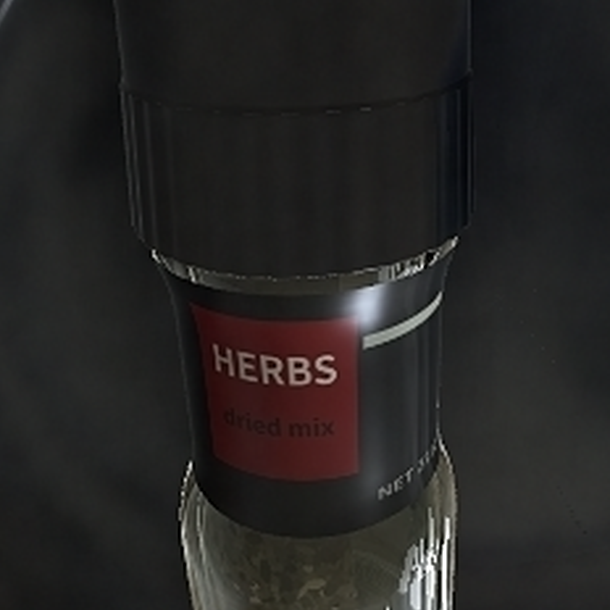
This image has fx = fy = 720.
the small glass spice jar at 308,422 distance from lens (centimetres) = 9.0
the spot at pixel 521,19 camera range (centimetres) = 10.0
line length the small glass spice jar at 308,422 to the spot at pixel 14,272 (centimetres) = 6.2
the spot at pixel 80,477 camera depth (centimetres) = 14.3
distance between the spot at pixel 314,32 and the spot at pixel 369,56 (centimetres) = 0.6
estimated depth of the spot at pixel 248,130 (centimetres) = 7.0
